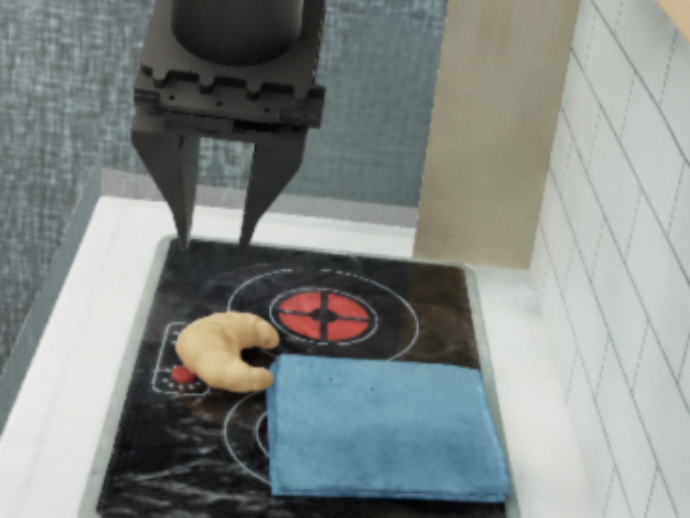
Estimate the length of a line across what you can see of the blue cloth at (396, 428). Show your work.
True size ≈ 11.1 cm
Endpoints: (267, 424), (497, 432)
Size in pixels = √((497 − 267)² + (432 − 424)²) = 230 px
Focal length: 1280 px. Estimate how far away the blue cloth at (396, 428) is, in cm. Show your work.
Depth = focal length × true size ÷ size in pixels = 1280 × 11.1 ÷ 230 = 61.8 cm
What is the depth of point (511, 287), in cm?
78.0
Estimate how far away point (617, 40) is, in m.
0.64
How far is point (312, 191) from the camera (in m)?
0.93
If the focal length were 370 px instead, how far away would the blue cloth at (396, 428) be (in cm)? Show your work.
Depth = focal length × true size ÷ size in pixels = 370 × 11.1 ÷ 230 = 17.9 cm
